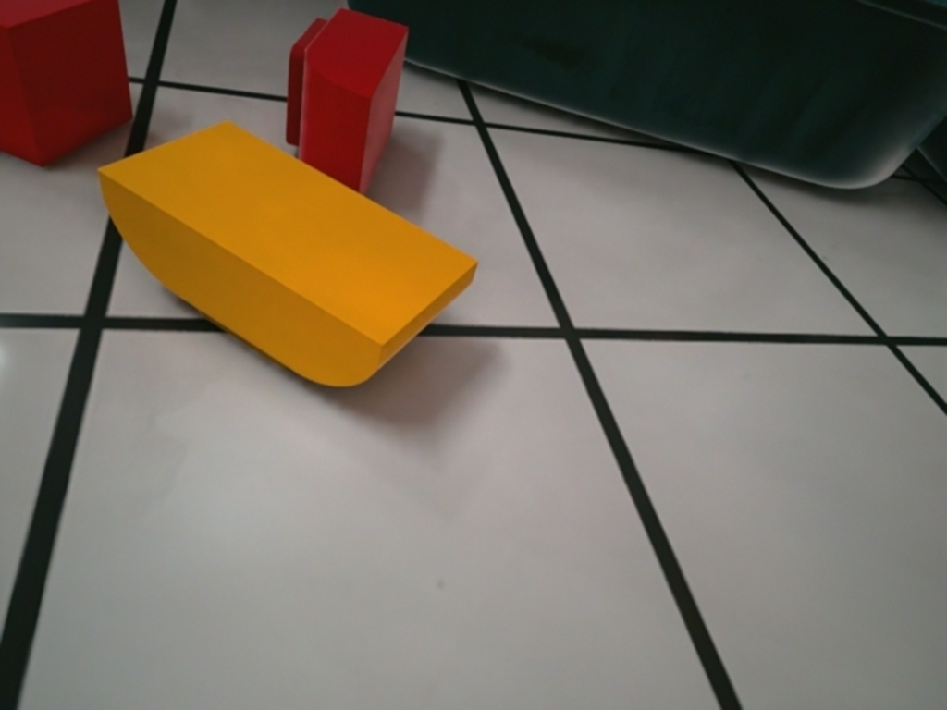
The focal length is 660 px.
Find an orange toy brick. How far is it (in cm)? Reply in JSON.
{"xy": [211, 226], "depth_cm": 11.5}
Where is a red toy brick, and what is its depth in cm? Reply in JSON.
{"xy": [357, 90], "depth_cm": 14.7}
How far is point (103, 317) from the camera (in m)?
0.127
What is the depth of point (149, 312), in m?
0.131
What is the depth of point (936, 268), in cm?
22.9
